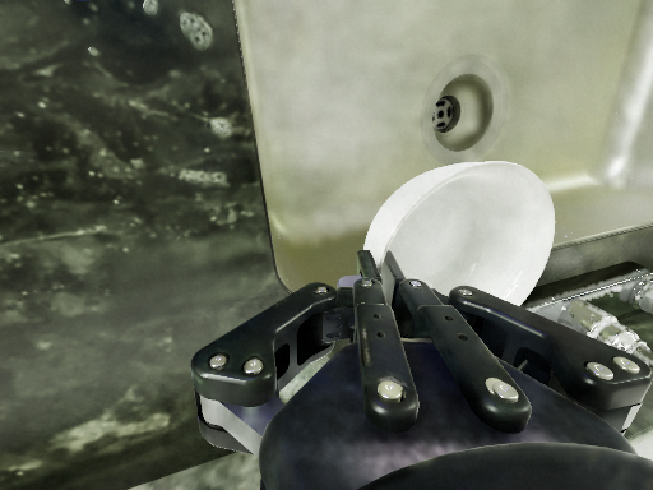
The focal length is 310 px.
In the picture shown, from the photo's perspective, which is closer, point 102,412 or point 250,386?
point 250,386

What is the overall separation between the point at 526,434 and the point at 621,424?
3.3 centimetres

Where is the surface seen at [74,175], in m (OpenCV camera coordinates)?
(-0.126, -0.035, 0.153)

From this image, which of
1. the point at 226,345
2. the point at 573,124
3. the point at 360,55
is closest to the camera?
the point at 226,345

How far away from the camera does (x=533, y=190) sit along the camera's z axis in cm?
16.7

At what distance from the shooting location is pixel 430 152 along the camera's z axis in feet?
1.23

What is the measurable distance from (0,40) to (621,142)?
644mm

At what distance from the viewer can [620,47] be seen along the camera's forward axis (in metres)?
0.39

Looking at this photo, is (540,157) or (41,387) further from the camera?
(540,157)

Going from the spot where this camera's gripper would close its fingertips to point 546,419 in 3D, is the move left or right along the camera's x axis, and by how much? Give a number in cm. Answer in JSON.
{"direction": "right", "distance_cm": 2.6}

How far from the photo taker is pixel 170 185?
168mm

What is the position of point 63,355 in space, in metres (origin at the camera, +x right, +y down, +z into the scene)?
(-0.160, 0.067, 0.185)

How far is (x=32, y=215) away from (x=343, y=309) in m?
0.16

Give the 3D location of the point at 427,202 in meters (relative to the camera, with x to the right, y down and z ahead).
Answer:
(0.066, -0.028, 0.199)

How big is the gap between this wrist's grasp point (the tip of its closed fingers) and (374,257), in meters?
0.01

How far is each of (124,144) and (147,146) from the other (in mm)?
10

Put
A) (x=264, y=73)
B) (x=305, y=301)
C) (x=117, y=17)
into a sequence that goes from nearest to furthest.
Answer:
1. (x=305, y=301)
2. (x=117, y=17)
3. (x=264, y=73)

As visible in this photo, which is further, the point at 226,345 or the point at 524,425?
the point at 226,345

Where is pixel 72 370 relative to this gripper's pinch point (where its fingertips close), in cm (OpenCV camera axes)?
(-18.4, 6.6, 2.0)

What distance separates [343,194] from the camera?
357 mm

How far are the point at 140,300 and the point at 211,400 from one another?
5.35 inches

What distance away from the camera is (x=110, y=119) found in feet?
0.49

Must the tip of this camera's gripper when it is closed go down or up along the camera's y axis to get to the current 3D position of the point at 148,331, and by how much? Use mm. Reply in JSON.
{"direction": "down", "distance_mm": 43}

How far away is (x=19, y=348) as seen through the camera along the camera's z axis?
176 millimetres

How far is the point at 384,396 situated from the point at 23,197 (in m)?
0.19

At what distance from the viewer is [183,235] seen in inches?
7.07

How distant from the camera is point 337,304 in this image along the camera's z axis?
11.9 centimetres
